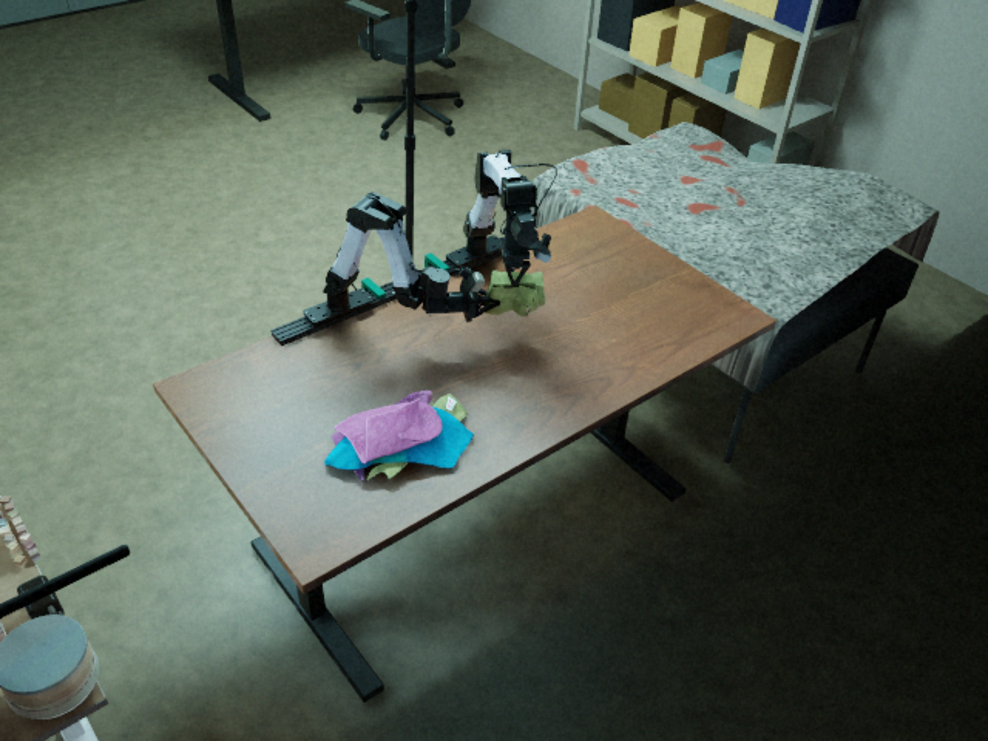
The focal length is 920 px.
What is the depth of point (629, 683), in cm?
265.4
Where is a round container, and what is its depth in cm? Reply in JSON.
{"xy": [53, 697], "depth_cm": 168.7}
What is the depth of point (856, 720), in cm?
259.5
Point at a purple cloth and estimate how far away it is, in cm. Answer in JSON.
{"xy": [365, 431], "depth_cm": 225.3}
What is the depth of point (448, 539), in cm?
301.8
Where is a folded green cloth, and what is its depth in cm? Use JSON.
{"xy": [524, 292], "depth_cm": 251.2}
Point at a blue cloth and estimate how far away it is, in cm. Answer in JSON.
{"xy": [456, 431], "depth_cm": 231.7}
